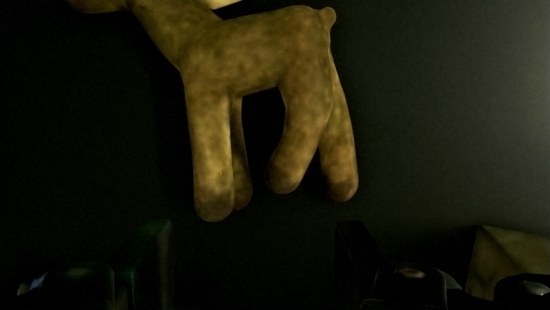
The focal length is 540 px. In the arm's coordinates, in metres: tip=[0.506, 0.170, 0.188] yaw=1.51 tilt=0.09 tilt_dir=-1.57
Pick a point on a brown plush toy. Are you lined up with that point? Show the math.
Brown plush toy: at (219, 83)
Going straight down, the gripper lands at: (294, 154)
Offset right in the image ≈ -0.043 m
Offset up in the image ≈ 0.041 m
Image right, in the arm's axes = (cos(yaw), sin(yaw)) = (cos(1.51), sin(1.51)) = (0.061, 0.998)
Image up, in the arm's axes = (-sin(yaw), cos(yaw)) = (-0.998, 0.061)
Move = offset right × image right + offset up × image up = -0.043 × (0.061, 0.998) + 0.041 × (-0.998, 0.061) = (-0.044, -0.040) m
Goal = tip + move = (0.506, 0.170) + (-0.044, -0.040) = (0.462, 0.130) m
Distance to move = √((-0.044)² + (-0.040)²) = 0.059 m
Lined up (within 0.02 m)? 0.059 ≥ 0.02, so no
